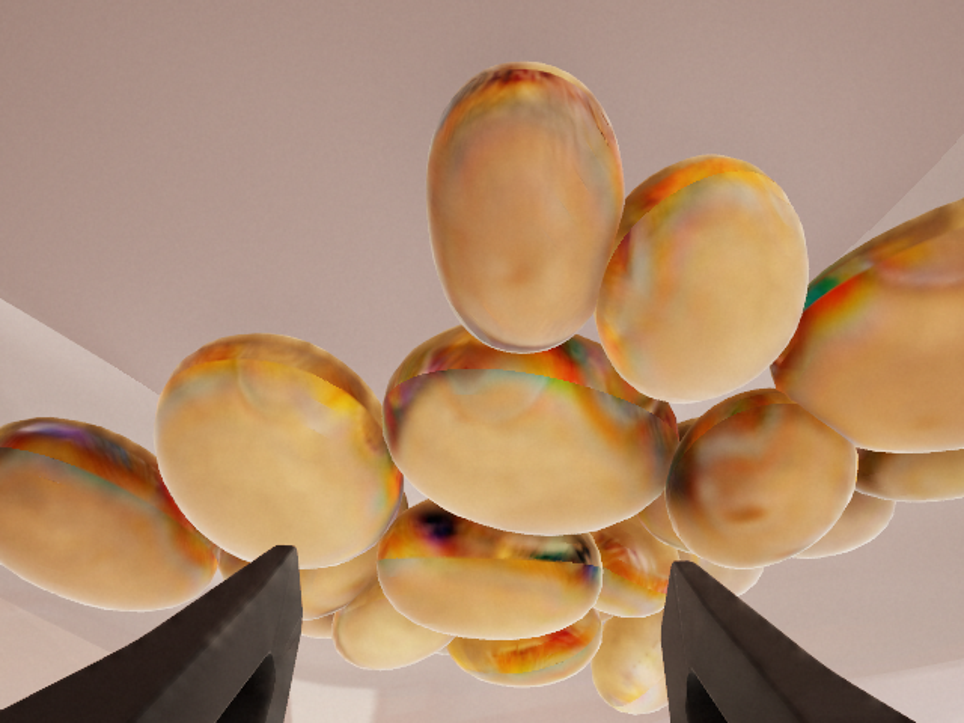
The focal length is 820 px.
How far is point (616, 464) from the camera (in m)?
0.189
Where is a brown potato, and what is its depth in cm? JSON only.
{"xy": [500, 274], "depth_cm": 14.9}
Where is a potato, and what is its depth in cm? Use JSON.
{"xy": [731, 270], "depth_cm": 14.3}
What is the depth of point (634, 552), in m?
0.249
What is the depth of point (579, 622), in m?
0.274
